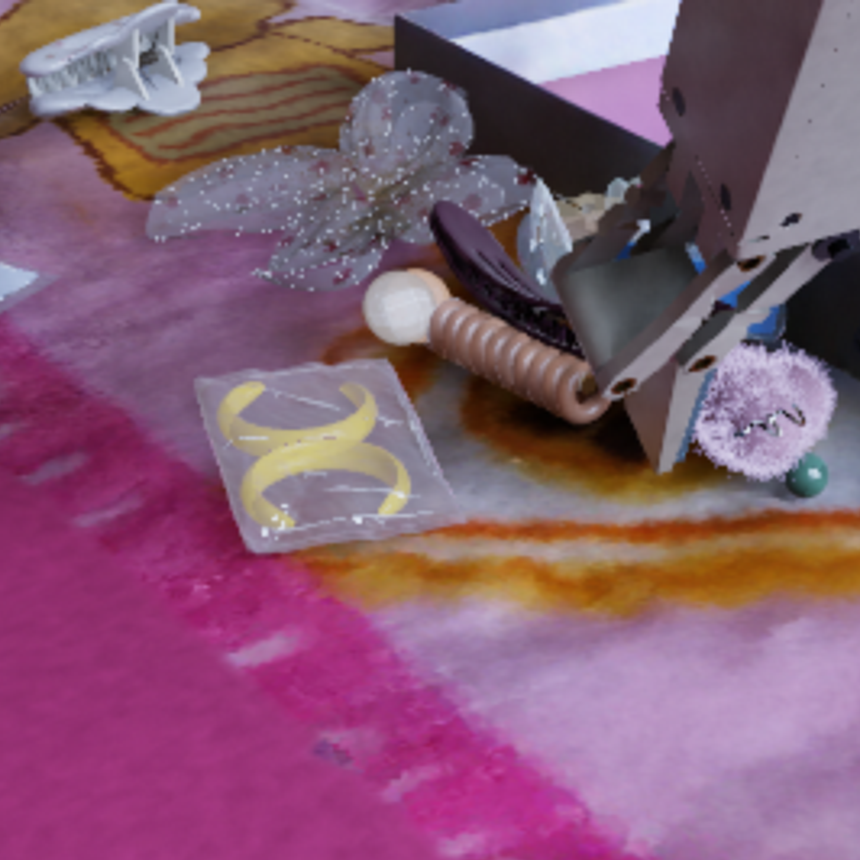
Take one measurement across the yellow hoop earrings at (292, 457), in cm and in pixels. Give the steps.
Actual span ≈ 5.1 cm
Opposite edges: (220, 471), (423, 434)
Span in the image = √((423 - 220)² + (471 - 434)²) = 206 px
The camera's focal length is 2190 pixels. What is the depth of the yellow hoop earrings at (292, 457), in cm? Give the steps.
Distance = focal length · actual span / span in the image = 2190 · 5.1 / 206 = 54.2 cm
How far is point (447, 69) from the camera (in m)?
0.72
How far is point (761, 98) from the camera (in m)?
0.38
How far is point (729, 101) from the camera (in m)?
0.40
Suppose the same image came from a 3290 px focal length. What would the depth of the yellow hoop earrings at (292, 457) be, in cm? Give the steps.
Distance = focal length · actual span / span in the image = 3290 · 5.1 / 206 = 81.5 cm
